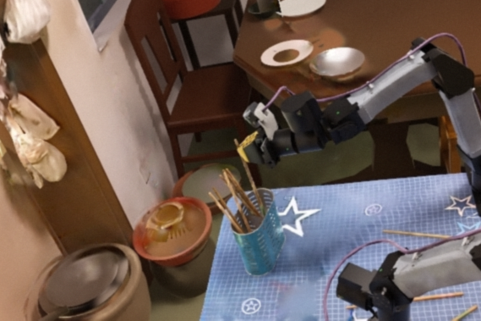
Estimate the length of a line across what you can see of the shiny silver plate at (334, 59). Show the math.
Actual size ≈ 19.7 cm
Opposite edges: (309, 65), (364, 58)
Size in the image = √((364 - 309)² + (65 - 58)²) = 55 px
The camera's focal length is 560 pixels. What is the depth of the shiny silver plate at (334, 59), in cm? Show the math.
Depth = focal length × actual size / size in the image = 560 × 19.7 / 55 = 200.6 cm
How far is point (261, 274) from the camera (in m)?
1.35
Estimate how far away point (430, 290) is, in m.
0.86
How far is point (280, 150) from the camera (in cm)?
119.8
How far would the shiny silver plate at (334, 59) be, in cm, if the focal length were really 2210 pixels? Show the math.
Depth = focal length × actual size / size in the image = 2210 × 19.7 / 55 = 791.6 cm
